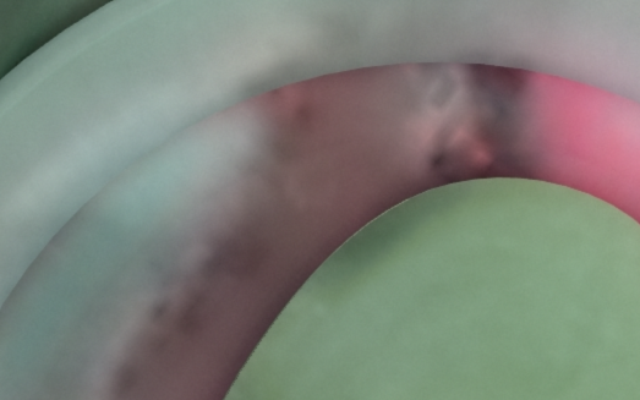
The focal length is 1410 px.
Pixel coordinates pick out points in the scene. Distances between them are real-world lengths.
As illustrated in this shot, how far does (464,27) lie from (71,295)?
5.2 centimetres

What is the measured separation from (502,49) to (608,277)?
0.098 ft

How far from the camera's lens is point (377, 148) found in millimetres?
160

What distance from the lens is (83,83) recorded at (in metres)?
0.15

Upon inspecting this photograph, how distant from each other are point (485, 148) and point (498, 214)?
0.01 meters

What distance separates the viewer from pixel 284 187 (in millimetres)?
159

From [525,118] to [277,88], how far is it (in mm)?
28

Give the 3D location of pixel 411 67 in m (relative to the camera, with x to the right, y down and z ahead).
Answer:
(0.010, -0.015, 0.160)

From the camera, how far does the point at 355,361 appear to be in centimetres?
14.1

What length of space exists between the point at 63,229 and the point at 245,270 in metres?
0.02

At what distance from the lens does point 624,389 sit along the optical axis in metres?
0.14

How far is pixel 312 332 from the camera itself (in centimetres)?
14.4

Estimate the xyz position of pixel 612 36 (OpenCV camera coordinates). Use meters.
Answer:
(0.031, -0.017, 0.149)

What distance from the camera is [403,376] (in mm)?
140

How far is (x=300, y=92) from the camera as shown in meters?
0.16

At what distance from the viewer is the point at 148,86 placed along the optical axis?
15.2 centimetres

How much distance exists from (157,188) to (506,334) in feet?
0.14

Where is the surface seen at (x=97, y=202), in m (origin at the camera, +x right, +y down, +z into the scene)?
(-0.024, 0.000, 0.157)
